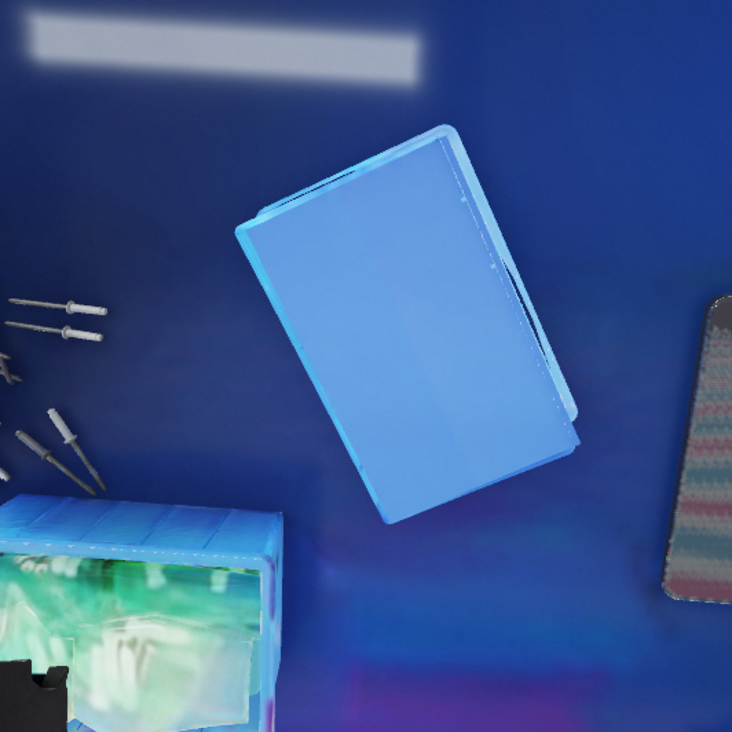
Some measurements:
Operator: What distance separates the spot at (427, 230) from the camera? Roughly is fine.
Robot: about 24 centimetres
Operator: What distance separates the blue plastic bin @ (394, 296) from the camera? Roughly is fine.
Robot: about 24 centimetres
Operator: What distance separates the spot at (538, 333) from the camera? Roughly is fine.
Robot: about 29 centimetres
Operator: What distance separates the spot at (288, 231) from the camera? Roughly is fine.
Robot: about 24 centimetres
